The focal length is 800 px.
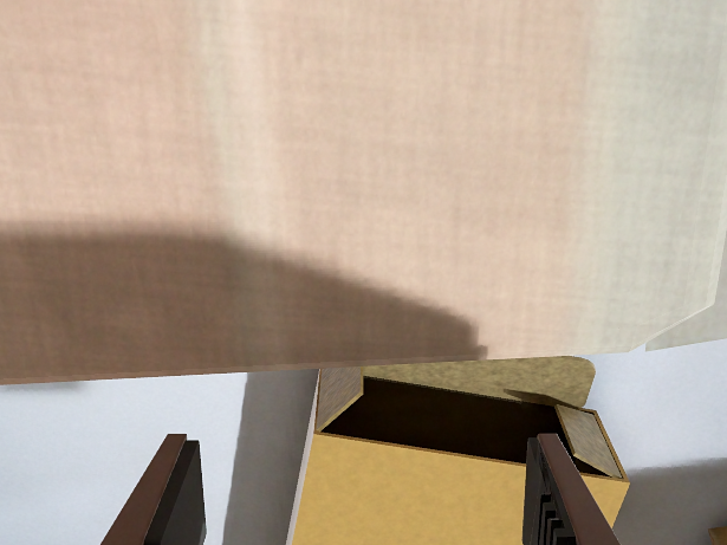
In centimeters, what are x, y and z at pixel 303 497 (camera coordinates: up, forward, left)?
(-7.1, 25.0, 1.9)

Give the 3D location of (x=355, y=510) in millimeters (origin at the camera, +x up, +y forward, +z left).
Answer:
(-75, 252, 3)

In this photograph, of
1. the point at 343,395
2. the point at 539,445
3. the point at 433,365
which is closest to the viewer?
the point at 539,445

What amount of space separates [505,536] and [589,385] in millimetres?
57

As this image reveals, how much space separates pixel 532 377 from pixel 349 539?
81 millimetres

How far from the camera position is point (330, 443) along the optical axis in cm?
24.2

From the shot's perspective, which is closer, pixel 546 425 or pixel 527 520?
pixel 527 520

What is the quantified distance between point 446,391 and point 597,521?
5.24 inches

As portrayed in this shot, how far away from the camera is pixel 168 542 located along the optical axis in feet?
0.489

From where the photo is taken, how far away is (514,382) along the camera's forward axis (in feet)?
0.890

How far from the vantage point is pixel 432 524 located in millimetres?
254

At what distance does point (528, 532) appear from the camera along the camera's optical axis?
0.575 feet

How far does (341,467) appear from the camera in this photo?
0.245 metres

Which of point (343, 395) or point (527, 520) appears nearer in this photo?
point (527, 520)

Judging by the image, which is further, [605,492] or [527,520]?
[605,492]

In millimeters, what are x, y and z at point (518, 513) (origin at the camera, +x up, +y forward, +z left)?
(-77, 253, -49)

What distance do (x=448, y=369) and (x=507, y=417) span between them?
0.033 meters

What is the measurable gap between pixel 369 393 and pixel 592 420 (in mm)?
78

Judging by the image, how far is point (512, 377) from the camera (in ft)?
0.883

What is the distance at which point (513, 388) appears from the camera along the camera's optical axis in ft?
0.900

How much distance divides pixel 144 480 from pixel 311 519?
0.105 metres

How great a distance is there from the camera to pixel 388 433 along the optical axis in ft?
0.939

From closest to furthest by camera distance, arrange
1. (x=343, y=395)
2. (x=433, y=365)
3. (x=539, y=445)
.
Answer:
(x=539, y=445) → (x=343, y=395) → (x=433, y=365)
